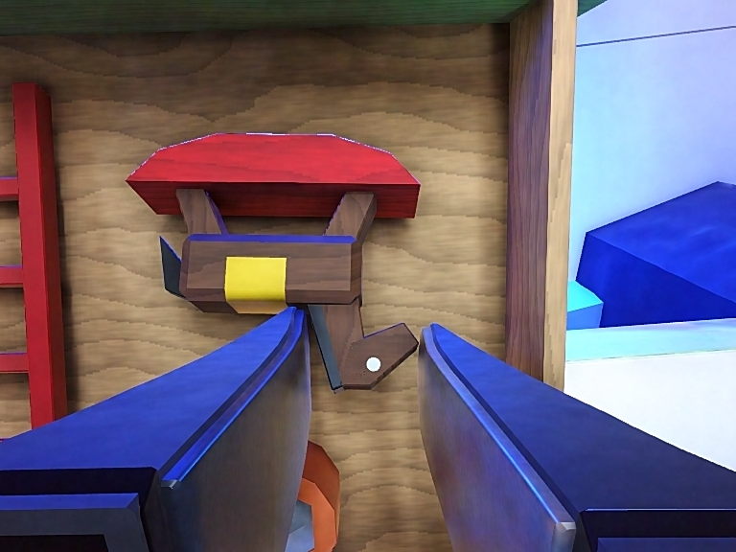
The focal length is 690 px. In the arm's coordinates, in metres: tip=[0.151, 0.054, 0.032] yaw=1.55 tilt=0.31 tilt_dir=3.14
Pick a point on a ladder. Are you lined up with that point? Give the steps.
Ladder: pixel (30, 196)
Going straight down, the gripper lands at: (365, 303)
Offset right in the picture ≈ -0.070 m
Offset up in the picture ≈ 0.025 m
Picture right, in the arm's axes = (cos(yaw), sin(yaw)) = (cos(1.55), sin(1.55)) = (0.021, 1.000)
Picture up, in the arm's axes = (-sin(yaw), cos(yaw)) = (-1.000, 0.021)
Move = offset right × picture right + offset up × picture up = -0.070 × (0.021, 1.000) + 0.025 × (-1.000, 0.021) = (-0.026, -0.069) m
New position = tip + move = (0.151, 0.054) + (-0.026, -0.069) = (0.125, -0.015) m
Distance to move = √((-0.026)² + (-0.069)²) = 0.074 m
Lined up (within 0.02 m)? 0.074 ≥ 0.02, so no
